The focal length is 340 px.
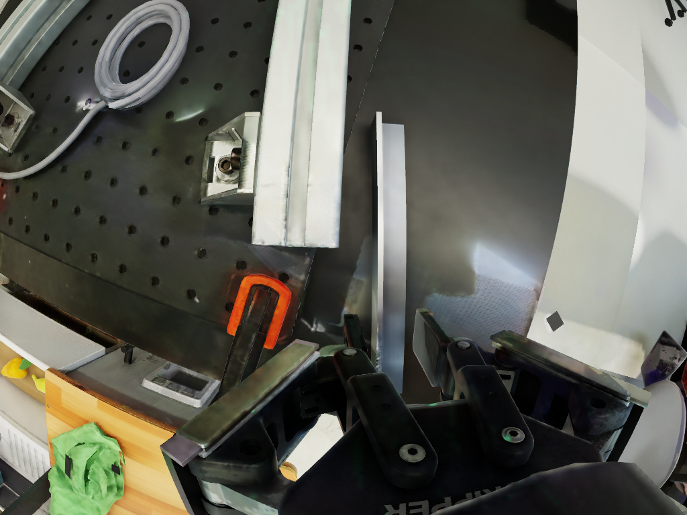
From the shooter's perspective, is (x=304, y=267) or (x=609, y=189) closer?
(x=304, y=267)

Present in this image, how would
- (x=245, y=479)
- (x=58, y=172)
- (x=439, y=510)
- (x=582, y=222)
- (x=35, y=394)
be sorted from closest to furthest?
(x=439, y=510)
(x=245, y=479)
(x=58, y=172)
(x=35, y=394)
(x=582, y=222)

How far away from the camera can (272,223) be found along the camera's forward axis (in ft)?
0.490

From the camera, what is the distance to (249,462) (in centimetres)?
6.6

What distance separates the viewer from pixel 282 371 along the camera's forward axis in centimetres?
9.9

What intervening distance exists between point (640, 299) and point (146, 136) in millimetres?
1599

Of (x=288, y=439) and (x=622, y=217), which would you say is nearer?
(x=288, y=439)

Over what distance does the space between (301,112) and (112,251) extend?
5.69 inches

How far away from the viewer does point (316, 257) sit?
0.663 ft

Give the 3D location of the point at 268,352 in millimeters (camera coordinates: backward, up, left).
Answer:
(-202, -58, 46)

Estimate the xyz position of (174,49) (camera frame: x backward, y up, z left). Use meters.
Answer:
(-0.168, 0.129, 0.105)

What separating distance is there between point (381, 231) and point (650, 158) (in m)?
1.615

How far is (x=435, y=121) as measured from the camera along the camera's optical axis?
20.4 cm

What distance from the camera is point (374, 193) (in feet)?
0.638

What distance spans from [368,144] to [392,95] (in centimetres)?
3.8

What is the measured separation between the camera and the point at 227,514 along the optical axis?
69 millimetres

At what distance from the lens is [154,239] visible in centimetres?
18.5
